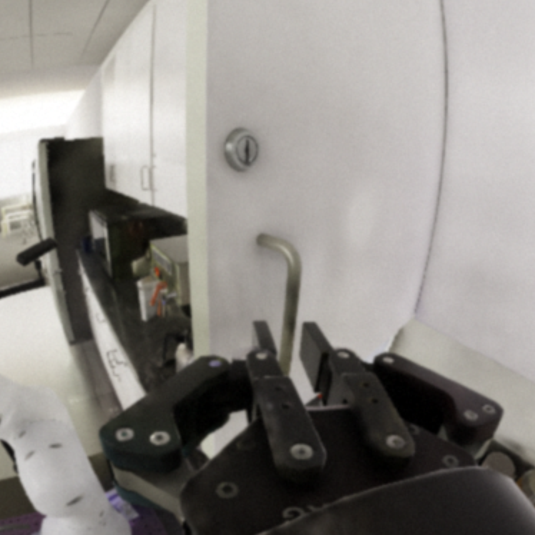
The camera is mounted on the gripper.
Give the sideways, vertical and forward/back distances from the fingertips to pixel (451, 82). Answer: Right 10.8 in, up 10.2 in, forward 8.4 in
Hey, is the hand aimed at pixel (261, 281) to within about 2 in? Answer yes or no. Answer: Yes
I need the approach-axis distance from the fingertips to pixel (261, 281). Answer: 1.4 in
